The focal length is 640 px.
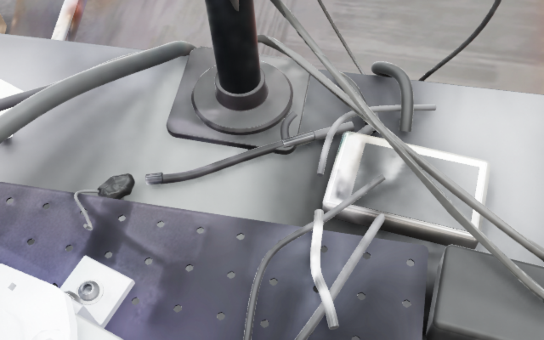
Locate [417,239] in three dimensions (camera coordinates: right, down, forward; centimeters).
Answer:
(9.0, 4.3, 39.2)

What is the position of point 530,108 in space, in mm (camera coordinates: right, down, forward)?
(179, -43, 441)

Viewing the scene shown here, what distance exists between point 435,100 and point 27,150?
288 millimetres

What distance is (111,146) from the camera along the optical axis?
0.44 metres

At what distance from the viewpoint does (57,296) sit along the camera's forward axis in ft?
0.98

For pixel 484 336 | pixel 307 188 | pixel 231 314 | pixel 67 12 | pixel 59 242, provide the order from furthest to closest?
1. pixel 67 12
2. pixel 307 188
3. pixel 59 242
4. pixel 231 314
5. pixel 484 336

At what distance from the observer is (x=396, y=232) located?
0.39m

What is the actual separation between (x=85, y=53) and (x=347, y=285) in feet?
0.90

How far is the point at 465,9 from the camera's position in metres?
1.53

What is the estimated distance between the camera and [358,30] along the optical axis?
4.962ft

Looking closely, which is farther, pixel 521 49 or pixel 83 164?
pixel 521 49

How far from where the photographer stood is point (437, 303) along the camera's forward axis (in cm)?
33.8

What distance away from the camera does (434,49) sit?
1466mm

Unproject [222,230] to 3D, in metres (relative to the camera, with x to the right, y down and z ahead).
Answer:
(-0.030, 0.037, 0.388)

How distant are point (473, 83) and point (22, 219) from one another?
1.19 m

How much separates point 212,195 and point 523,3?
1.35m

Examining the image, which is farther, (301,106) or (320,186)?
(301,106)

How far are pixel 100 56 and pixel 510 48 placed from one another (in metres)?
1.20

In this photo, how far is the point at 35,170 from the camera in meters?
0.43

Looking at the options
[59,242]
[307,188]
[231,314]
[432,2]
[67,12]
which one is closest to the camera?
[231,314]

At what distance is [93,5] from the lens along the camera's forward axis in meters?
1.61

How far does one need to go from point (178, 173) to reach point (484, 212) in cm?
19.2

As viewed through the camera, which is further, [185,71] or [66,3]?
[66,3]
